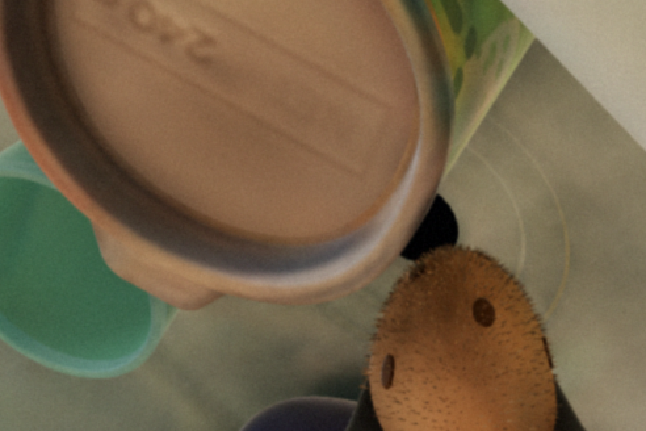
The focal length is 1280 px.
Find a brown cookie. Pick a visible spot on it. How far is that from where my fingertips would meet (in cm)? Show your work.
Where the fingertips would meet: pixel (462, 372), depth ≈ 21.3 cm
Brown cookie: pixel (470, 415), depth ≈ 17.5 cm
Forward = object depth − fingertip depth = 17.5 − 21.3 = -3.8 cm
Right of the fingertips ≈ -0.1 cm
Down from the fingertips ≈ 0.0 cm
Distance = √(forward² + right² + down²) = √((-3.8)² + (-0.1)² + 0.0²) = 3.8 cm
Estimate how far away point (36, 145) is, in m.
0.176
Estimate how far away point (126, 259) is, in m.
0.182
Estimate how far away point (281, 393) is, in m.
0.279
